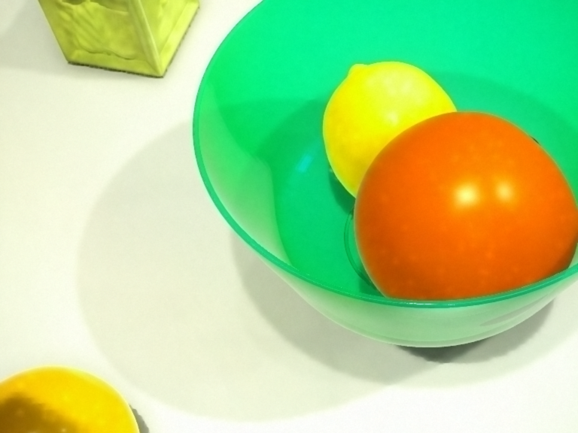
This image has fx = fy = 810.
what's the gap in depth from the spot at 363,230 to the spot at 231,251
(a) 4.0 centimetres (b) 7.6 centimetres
b
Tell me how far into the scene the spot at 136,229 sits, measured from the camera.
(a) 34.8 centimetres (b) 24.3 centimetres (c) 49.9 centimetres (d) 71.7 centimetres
a
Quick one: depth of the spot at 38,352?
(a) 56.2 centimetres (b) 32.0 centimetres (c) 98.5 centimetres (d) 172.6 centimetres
b
